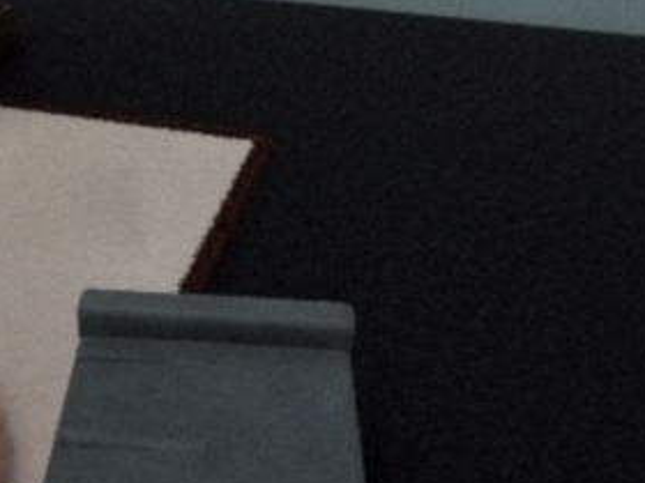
From the lens, the spot at pixel [302, 366] is about 180 mm away.
Looking through the camera, the spot at pixel [519, 79] is about 393 mm away.
Between the spot at pixel [372, 424] and the spot at pixel [330, 219], the more distant from the lens is the spot at pixel [330, 219].
The segment joining the spot at pixel [519, 79] and the spot at pixel [302, 366] has a length of 249 mm.
